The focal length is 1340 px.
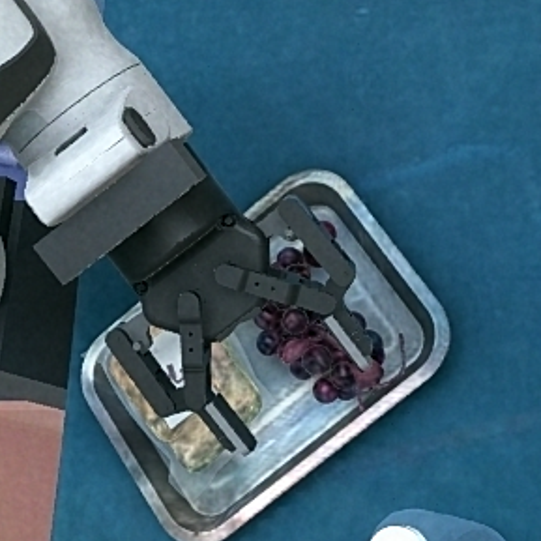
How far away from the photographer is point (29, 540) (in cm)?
163.2

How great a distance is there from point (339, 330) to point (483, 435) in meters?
0.21

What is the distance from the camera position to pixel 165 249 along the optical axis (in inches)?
28.52

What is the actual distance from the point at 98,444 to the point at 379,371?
242mm

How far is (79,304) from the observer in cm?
105.4

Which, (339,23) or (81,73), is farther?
(339,23)

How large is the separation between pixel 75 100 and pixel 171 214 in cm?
7.8

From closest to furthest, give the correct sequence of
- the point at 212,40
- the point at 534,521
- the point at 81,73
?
the point at 81,73
the point at 534,521
the point at 212,40

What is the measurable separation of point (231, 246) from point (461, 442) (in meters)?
0.26

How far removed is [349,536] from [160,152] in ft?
1.20

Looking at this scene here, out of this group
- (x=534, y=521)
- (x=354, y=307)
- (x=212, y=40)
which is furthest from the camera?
(x=212, y=40)

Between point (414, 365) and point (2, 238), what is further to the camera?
point (2, 238)

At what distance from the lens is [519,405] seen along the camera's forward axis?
2.955ft

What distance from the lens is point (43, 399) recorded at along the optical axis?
131.1 cm

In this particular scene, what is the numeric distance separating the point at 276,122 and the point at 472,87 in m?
0.15

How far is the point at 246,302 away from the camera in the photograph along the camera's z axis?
75.1 centimetres

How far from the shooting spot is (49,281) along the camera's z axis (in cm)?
113.6

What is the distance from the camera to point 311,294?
0.74m

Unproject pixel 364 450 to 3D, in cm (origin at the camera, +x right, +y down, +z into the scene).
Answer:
(6.6, 12.7, 93.6)

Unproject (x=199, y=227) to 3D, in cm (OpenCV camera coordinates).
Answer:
(-3.8, -2.3, 72.7)

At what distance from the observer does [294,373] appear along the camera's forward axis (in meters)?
0.95

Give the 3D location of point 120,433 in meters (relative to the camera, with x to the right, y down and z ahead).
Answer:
(-0.112, 0.121, 0.994)

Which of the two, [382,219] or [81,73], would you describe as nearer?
[81,73]
